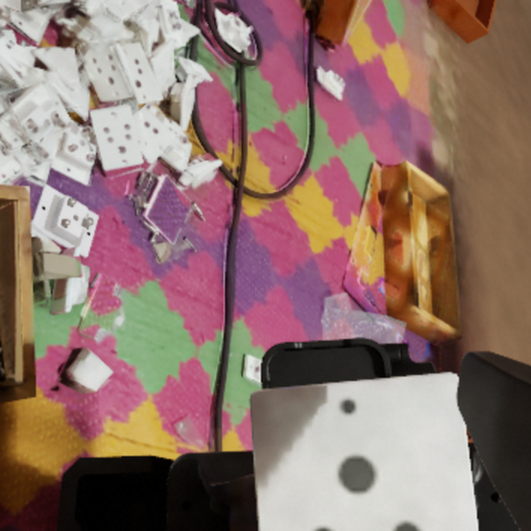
What translation, sideways and vertical only, points the jaws at point (239, 473)?
Needs 1.3 cm right and 6.9 cm down to point at point (239, 473).
Would a 16 cm advance of the TCP along its approach vector fall short of point (239, 473)?
No.
Tell me whether point (276, 360) is left or right of the end effector.
Right.
I want to know how far point (273, 375) is from the camera.
Estimated at 25.0 cm.
I need to line up with point (273, 375). How far sideways?
Probably 3.2 cm right.
Teleop check — nudging the hand 7 cm forward, would it still be short of point (276, 360)?
Yes.
